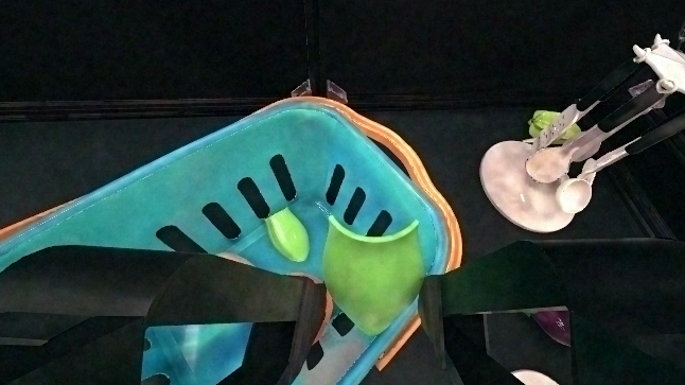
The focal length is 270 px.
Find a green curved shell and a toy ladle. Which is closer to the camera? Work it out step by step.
Green curved shell: at (383, 265), depth ≈ 7.6 cm
Toy ladle: at (580, 192), depth ≈ 31.3 cm
Depths: 7.6 < 31.3
Closer to the camera: green curved shell
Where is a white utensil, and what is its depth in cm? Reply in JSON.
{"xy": [559, 126], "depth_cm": 28.6}
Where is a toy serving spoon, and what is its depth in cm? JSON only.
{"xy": [536, 165], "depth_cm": 31.5}
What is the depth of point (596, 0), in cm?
33.3
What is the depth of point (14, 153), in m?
0.29
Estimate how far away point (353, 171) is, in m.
0.24
